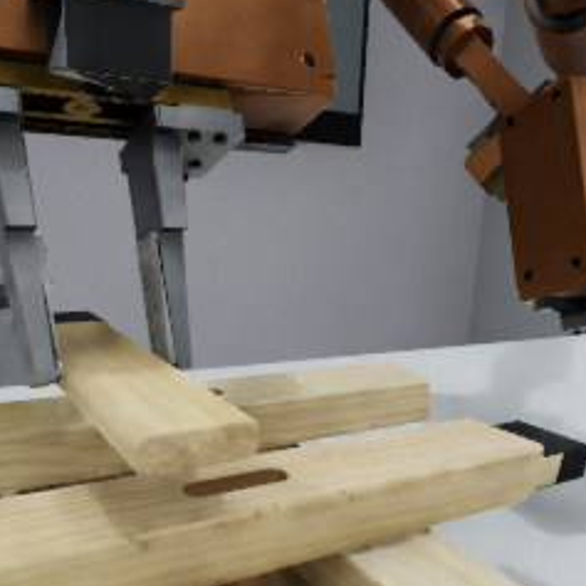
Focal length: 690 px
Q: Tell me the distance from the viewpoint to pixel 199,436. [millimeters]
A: Pixel 199,436 sits about 144 mm away.
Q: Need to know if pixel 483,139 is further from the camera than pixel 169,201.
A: Yes
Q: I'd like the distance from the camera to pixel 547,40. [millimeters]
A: I'd say 504 mm.
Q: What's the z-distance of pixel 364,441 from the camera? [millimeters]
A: 218 mm from the camera.
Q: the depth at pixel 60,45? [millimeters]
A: Its depth is about 177 mm.
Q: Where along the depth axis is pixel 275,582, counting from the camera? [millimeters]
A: About 209 mm from the camera.
